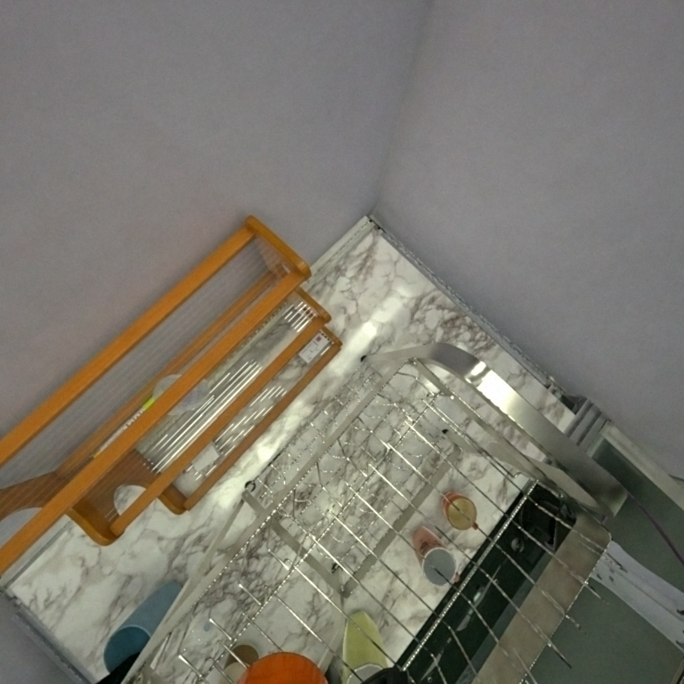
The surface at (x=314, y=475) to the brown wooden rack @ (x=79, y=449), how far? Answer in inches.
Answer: 16.2 in
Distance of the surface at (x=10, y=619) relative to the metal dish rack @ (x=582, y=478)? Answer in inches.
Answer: 40.7 in
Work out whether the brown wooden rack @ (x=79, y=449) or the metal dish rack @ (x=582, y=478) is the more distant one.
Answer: the brown wooden rack
